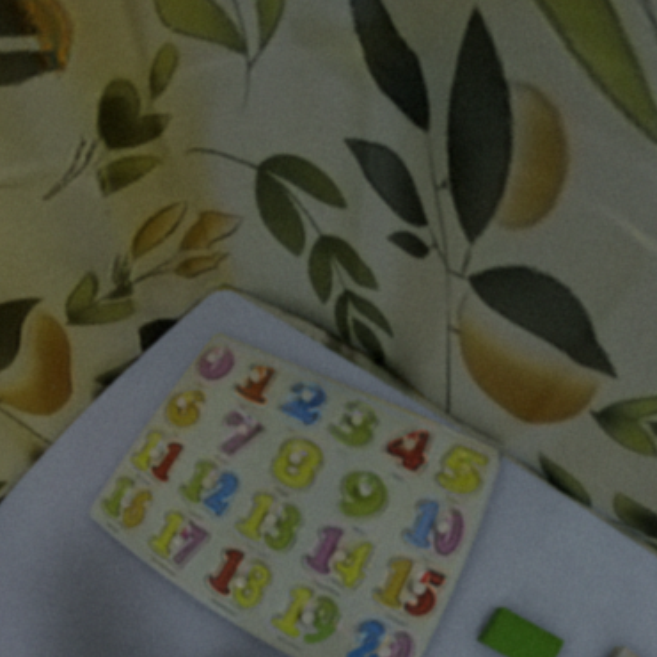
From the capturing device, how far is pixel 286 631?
22.2 cm

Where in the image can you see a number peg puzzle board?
(356,602)

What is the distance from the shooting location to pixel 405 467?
0.971ft

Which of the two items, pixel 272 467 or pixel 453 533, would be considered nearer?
pixel 453 533

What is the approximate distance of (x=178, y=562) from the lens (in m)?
0.255

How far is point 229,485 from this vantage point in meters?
0.294

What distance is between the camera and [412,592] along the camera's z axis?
0.773 ft

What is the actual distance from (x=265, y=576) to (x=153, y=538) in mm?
96

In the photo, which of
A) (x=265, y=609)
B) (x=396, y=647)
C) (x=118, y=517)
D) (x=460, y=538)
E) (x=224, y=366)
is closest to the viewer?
(x=396, y=647)

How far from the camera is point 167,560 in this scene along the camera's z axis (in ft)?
0.839

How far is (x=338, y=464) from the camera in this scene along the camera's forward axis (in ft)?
0.989

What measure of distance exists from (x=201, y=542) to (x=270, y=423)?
113 mm

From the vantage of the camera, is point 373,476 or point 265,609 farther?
point 373,476

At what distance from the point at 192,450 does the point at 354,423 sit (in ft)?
0.449

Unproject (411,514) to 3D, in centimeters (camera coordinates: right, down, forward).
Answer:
(6.2, 13.5, 27.3)

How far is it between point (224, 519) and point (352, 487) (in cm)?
10.2

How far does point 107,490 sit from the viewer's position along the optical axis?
29.2 cm

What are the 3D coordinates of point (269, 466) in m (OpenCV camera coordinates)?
(-0.047, 0.108, 0.303)
